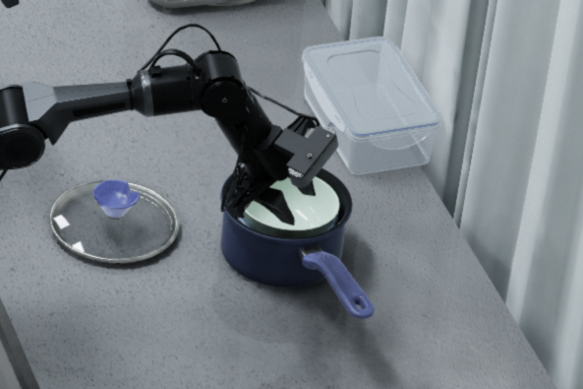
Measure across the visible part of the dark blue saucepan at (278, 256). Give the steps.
True span ≈ 14.5 cm
Endpoints: (232, 266), (343, 243)
Span in the image = √((343 - 232)² + (266 - 243)²) = 113 px
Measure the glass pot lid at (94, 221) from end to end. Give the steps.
True span ≈ 16.8 cm
Endpoints: (49, 221), (178, 221)
Span in the image = 178 - 49 = 129 px
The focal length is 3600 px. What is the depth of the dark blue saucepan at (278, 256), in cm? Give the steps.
Depth = focal length × true span / span in the image = 3600 × 14.5 / 113 = 461.9 cm
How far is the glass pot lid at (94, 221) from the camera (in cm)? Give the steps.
Depth = focal length × true span / span in the image = 3600 × 16.8 / 129 = 468.8 cm
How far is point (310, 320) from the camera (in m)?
4.558
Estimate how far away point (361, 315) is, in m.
4.421
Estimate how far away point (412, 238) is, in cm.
470.4
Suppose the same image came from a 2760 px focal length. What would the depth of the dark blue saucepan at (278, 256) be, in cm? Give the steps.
Depth = focal length × true span / span in the image = 2760 × 14.5 / 113 = 354.2 cm
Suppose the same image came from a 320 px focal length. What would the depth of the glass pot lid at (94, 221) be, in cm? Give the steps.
Depth = focal length × true span / span in the image = 320 × 16.8 / 129 = 41.7 cm
